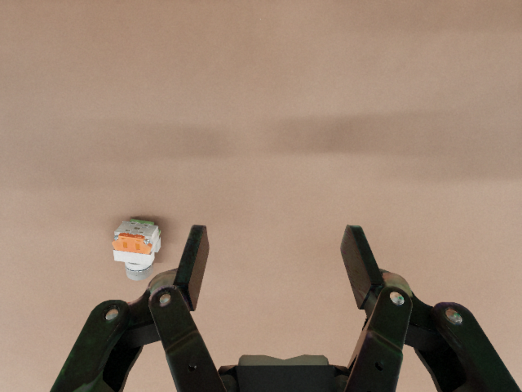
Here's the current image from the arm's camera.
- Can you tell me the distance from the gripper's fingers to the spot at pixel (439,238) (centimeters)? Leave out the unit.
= 22.9
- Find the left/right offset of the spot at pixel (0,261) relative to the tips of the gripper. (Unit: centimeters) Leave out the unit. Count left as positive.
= 31.6
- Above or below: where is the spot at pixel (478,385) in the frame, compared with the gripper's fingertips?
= below
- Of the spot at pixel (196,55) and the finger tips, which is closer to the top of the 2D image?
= the spot at pixel (196,55)
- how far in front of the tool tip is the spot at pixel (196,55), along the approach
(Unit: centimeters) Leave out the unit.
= 11.3
